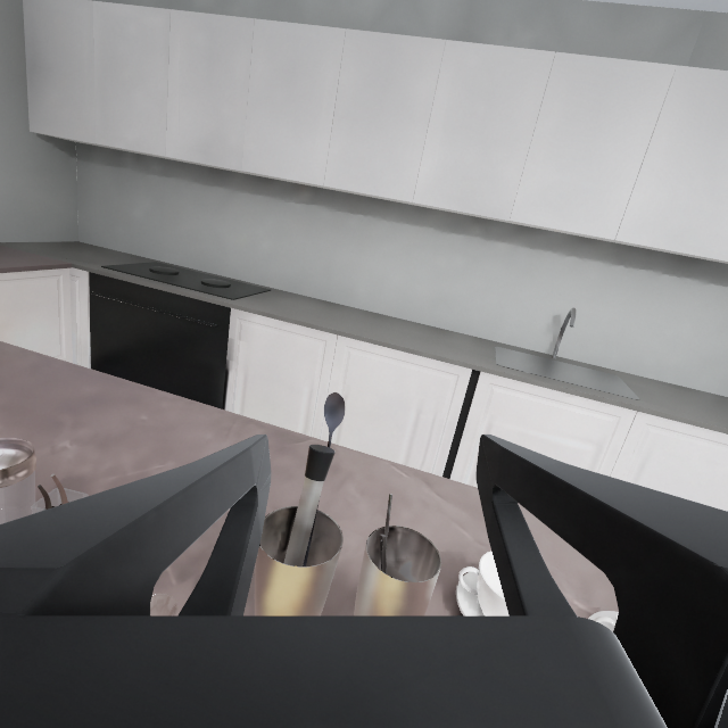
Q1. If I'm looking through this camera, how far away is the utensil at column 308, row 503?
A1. 494mm

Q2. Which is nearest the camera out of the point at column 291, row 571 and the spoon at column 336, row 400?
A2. The point at column 291, row 571

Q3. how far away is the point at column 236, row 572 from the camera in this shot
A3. 93mm

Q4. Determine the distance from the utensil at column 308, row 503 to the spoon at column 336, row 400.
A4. 119mm

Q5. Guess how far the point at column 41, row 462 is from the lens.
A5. 765mm

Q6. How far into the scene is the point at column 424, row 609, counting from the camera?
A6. 478mm

